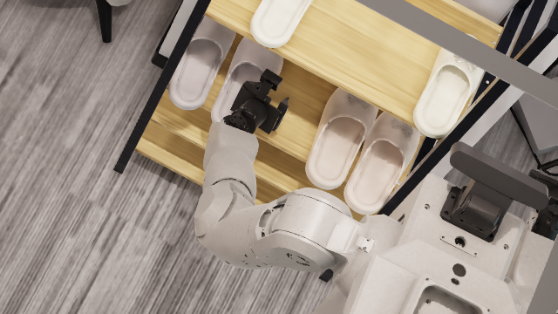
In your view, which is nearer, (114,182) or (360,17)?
(360,17)

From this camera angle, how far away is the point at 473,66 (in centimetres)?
376.0

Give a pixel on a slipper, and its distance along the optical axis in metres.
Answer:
(350,112), 4.060 metres

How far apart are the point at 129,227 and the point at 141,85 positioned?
14.79 inches

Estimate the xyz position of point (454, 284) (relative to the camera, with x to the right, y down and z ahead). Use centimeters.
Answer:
(27.6, 20.1, 291.7)

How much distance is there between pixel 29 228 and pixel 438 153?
1.110 metres

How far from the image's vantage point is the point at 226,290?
4.451m

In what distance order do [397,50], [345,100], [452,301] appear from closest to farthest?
[452,301]
[397,50]
[345,100]

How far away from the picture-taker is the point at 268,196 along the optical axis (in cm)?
444.1

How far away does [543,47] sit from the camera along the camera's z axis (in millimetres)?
3296

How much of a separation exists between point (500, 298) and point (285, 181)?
1.377 meters

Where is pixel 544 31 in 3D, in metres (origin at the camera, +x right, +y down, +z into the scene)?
(0.465, -0.219, 3.254)

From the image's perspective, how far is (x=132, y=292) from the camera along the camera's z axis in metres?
4.387

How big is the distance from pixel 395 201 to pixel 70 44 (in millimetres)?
1020

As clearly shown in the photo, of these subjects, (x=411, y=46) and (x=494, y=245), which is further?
(x=411, y=46)

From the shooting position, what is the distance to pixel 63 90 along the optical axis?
4.531m

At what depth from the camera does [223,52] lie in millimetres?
4060

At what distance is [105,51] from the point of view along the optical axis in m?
4.599
